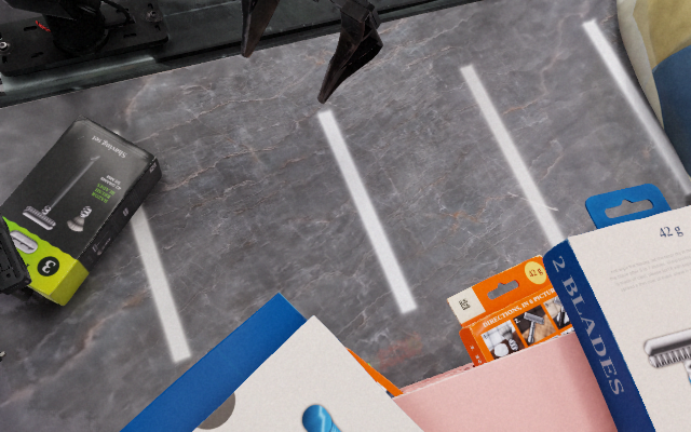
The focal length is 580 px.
1. Tell me if the black shaving razor box near (x=108, y=171) is farther away than the spot at (x=584, y=365). (yes/no)
Yes
2. How much distance lies between the black shaving razor box near (x=108, y=171) and the spot at (x=83, y=146), point to point?
Approx. 41 millimetres
3. Need depth of the spot at (x=70, y=220) from the camera.
Approx. 596 millimetres
